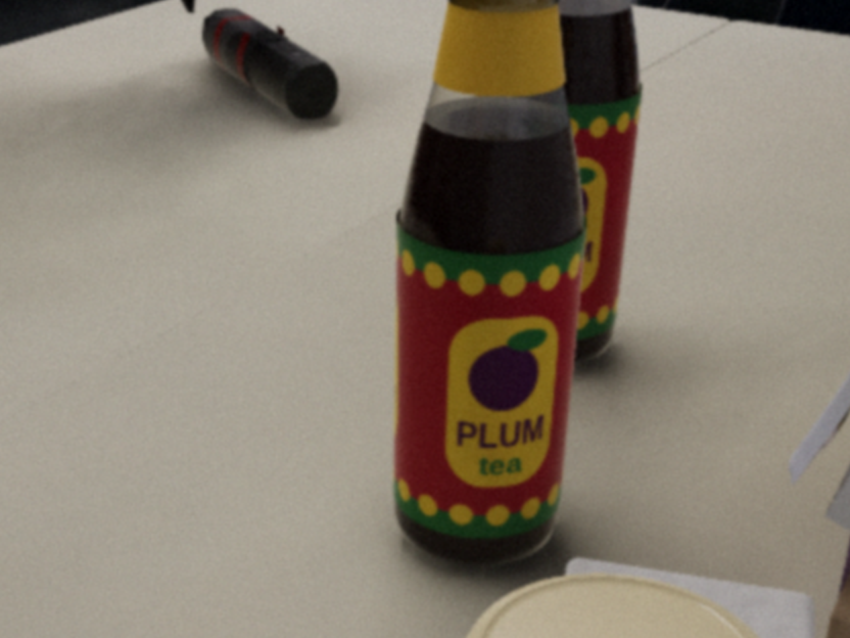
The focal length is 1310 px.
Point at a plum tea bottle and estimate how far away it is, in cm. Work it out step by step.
Location: (487, 187)
Opposite edges: (396, 238), (586, 243)
Apparent size = √((586 - 396)² + (243 - 238)²) = 190 px
Real size ≈ 5.1 cm
Distance = focal length × real size / apparent size = 1310 × 5.1 / 190 = 35.2 cm
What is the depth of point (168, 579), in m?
0.396
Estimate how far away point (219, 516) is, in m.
0.424
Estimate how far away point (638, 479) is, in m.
0.442
